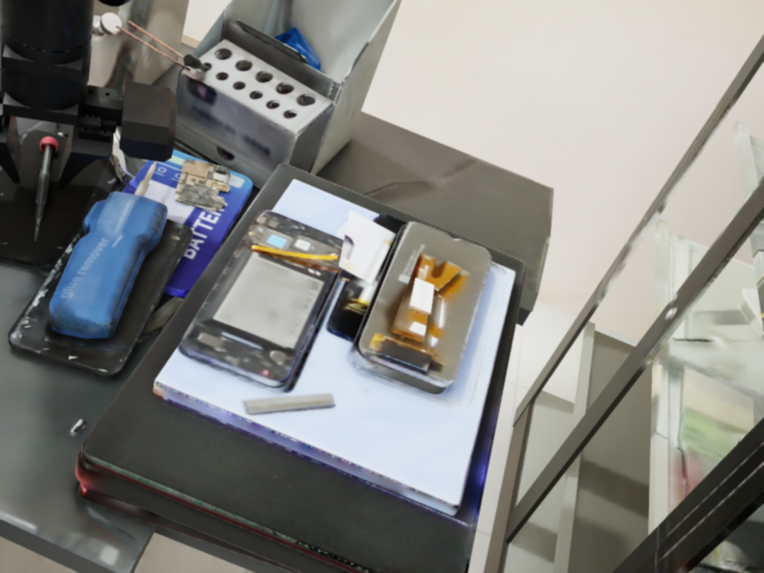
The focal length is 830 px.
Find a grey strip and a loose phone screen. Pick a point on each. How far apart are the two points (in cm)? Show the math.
Grey strip: pixel (310, 401), depth ≈ 52.6 cm
Loose phone screen: pixel (405, 341), depth ≈ 57.3 cm
Difference in the image plane ≈ 7.1 cm
Depth difference = 57.3 - 52.6 = 4.7 cm
Straight-line distance = √(difference in the image plane² + depth difference²) = √(7.1² + 4.7²) = 8.5 cm
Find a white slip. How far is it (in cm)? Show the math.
Position in the image: (370, 235)
Opposite edges: (344, 239), (384, 258)
Size in pixels = √((384 - 344)² + (258 - 239)²) = 44 px
Real size ≈ 3.6 cm
Distance from the camera = focal length · real size / size in pixels = 830 · 3.6 / 44 = 67.9 cm
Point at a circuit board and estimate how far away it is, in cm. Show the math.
Position in the image: (195, 175)
Opposite edges: (179, 178), (228, 192)
Size in pixels = √((228 - 179)² + (192 - 178)²) = 51 px
Real size ≈ 4.3 cm
Distance from the camera = focal length · real size / size in pixels = 830 · 4.3 / 51 = 70.0 cm
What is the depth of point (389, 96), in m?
1.812
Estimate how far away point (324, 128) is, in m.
0.762
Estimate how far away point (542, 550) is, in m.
1.398
